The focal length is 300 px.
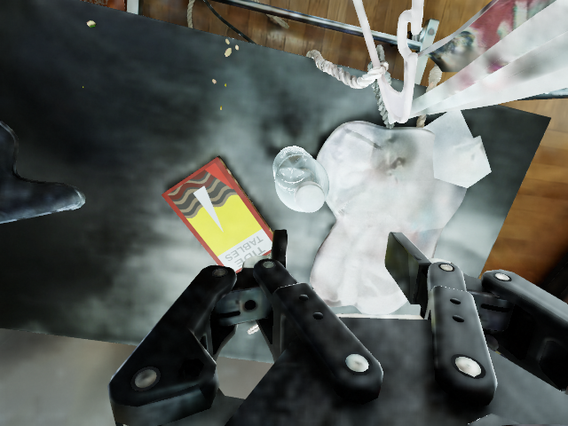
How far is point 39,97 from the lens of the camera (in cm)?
42.8

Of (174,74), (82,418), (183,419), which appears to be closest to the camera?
(183,419)

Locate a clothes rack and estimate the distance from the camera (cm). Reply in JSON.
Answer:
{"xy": [328, 24], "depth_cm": 70.7}

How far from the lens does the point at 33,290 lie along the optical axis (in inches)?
20.58

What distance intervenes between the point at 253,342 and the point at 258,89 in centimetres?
45.9

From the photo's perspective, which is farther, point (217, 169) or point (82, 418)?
point (82, 418)

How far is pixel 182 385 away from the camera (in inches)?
2.66

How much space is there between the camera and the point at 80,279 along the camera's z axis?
1.707 ft

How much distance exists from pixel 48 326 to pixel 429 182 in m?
0.717

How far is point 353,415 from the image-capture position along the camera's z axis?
0.208ft

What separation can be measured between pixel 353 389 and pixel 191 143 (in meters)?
0.449

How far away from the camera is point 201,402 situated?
6.9cm

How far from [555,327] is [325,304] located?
0.237ft

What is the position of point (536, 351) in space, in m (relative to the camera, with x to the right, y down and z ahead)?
(0.083, 0.046, 0.098)

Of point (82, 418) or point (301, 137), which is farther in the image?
point (82, 418)

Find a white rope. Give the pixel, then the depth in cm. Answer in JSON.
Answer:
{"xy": [335, 73], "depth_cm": 32.9}

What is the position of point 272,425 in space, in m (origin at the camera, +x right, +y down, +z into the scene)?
(-0.002, 0.044, 0.062)

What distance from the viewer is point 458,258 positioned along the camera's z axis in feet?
1.791

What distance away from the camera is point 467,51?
34.1 centimetres

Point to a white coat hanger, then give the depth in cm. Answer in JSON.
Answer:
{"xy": [392, 98], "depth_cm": 30.2}
